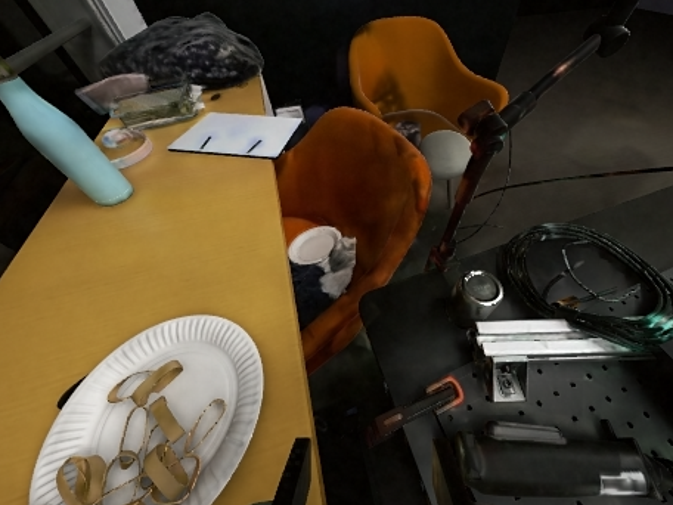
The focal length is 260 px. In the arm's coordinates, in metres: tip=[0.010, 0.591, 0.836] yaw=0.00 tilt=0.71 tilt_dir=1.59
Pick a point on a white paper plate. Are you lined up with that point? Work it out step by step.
White paper plate: at (238, 381)
Going straight down, the gripper lands at: (374, 455)
Gap right in the image ≈ -0.166 m
Gap up in the image ≈ 0.068 m
Image right, in the arm's axes = (cos(yaw), sin(yaw)) = (cos(0.00), sin(0.00)) = (1.000, 0.000)
Image up, in the arm's axes = (-sin(yaw), cos(yaw)) = (0.000, 1.000)
Move = gap right · image right + gap up · image up = -0.166 · (1.000, 0.000) + 0.068 · (0.000, 1.000) = (-0.166, 0.068) m
Goal = tip + move = (0.010, 0.591) + (-0.166, 0.068) = (-0.156, 0.659) m
Distance to move = √((-0.166)² + 0.068²) = 0.179 m
Lined up (within 0.02 m)? 0.179 ≥ 0.02, so no
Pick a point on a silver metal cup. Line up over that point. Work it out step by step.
Silver metal cup: at (483, 293)
Going straight down, the gripper lands at: (374, 455)
Gap right in the image ≈ 0.137 m
Gap up in the image ≈ 0.149 m
Image right, in the arm's axes = (cos(yaw), sin(yaw)) = (cos(0.00), sin(0.00)) = (1.000, 0.000)
Image up, in the arm's axes = (-sin(yaw), cos(yaw)) = (0.000, 1.000)
Move = gap right · image right + gap up · image up = 0.137 · (1.000, 0.000) + 0.149 · (0.000, 1.000) = (0.137, 0.149) m
Goal = tip + move = (0.010, 0.591) + (0.137, 0.149) = (0.147, 0.740) m
Distance to move = √(0.137² + 0.149²) = 0.202 m
Lined up before moving (within 0.02 m)? 0.202 ≥ 0.02, so no
